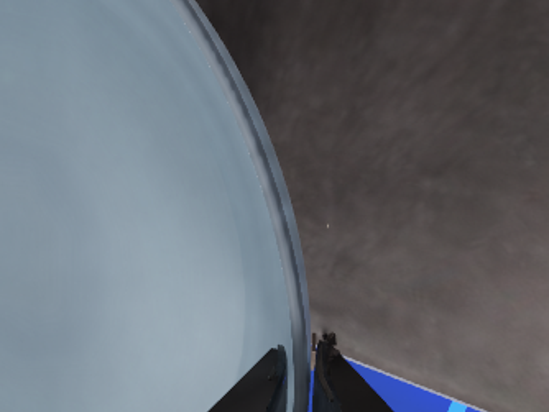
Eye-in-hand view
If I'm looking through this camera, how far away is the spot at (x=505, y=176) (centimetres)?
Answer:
Somewhere near 21.3 centimetres.
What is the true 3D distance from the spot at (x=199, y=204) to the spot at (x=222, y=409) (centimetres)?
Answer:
They're about 5.6 centimetres apart.
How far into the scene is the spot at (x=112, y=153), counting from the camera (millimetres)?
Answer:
The depth is 156 millimetres.
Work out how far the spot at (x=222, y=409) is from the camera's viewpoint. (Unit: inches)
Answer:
I'd say 4.0 inches.
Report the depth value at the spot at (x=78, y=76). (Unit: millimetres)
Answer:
I'd estimate 155 millimetres.
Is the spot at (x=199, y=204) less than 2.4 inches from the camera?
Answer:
no
